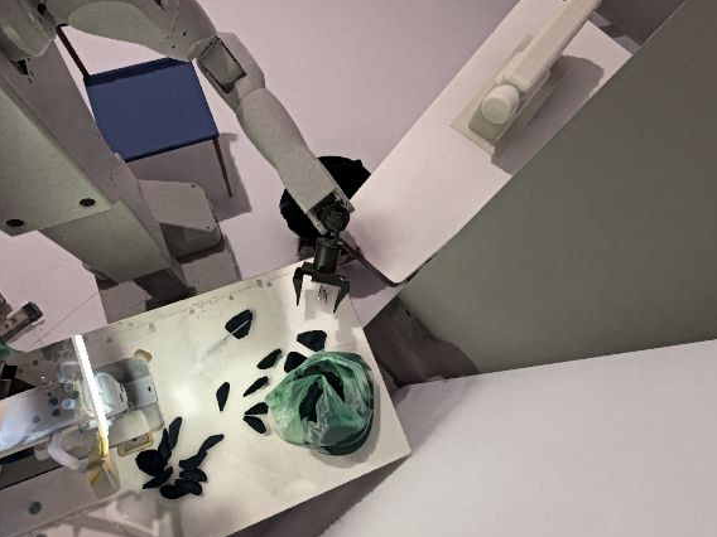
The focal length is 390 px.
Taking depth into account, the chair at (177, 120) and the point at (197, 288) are 0.61 meters apart.
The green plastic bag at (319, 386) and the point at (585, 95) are 1.25 meters apart.
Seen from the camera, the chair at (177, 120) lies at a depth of 1.39 meters.
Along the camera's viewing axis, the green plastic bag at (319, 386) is 0.84 meters out.
